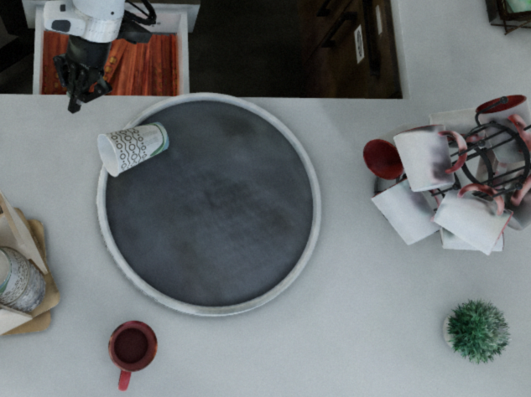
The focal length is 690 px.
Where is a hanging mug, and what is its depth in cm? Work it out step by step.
Pixel: (428, 157)
Edges: (403, 165), (466, 145)
Apparent size = sqrt((466 - 403)^2 + (165 - 145)^2) = 66 px
Physical size: about 11.1 cm
Depth = focal length * physical size / apparent size = 690 * 11.1 / 66 = 116.0 cm
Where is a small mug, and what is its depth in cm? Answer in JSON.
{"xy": [127, 342], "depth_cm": 132.2}
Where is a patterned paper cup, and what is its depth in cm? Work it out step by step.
Pixel: (145, 137)
Edges: (100, 156), (168, 142)
Apparent size = sqrt((168 - 100)^2 + (156 - 142)^2) = 69 px
Physical size: about 13.9 cm
Depth = focal length * physical size / apparent size = 690 * 13.9 / 69 = 139.0 cm
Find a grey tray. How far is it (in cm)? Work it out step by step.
Pixel: (232, 243)
Edges: (96, 204), (321, 204)
Apparent size = 321 - 96 = 225 px
Physical size: about 46.1 cm
Depth = focal length * physical size / apparent size = 690 * 46.1 / 225 = 141.4 cm
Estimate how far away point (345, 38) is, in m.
1.961
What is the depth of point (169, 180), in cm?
139.9
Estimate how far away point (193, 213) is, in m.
1.386
